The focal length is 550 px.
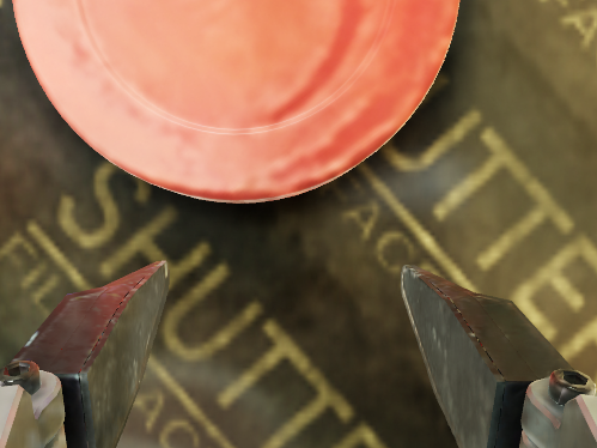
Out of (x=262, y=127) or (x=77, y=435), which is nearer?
(x=77, y=435)

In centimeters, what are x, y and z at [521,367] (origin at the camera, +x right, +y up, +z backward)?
(3.3, -2.1, -8.3)

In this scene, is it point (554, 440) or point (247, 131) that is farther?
point (247, 131)

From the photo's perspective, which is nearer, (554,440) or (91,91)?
(554,440)

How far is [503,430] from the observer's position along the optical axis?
8.2 centimetres

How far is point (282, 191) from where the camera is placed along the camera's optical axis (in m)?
0.154

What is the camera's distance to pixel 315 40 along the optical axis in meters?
0.154

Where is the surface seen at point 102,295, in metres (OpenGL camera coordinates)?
(-0.037, -0.013, -0.100)

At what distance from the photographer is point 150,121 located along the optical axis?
15.1cm

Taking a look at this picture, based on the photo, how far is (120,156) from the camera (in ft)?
0.494

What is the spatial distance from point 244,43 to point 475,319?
99mm

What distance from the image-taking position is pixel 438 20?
0.506 ft

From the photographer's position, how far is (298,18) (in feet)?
0.505

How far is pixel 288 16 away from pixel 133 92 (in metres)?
0.049

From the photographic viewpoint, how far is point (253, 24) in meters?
0.153

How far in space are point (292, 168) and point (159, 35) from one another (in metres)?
0.053

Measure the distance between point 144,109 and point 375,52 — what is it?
0.218ft

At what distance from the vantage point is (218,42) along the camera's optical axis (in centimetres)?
15.3

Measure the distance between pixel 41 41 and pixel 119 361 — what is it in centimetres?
10.2

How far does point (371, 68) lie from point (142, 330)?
94mm

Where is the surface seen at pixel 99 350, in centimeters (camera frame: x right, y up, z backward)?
(-3.1, -1.9, -8.2)
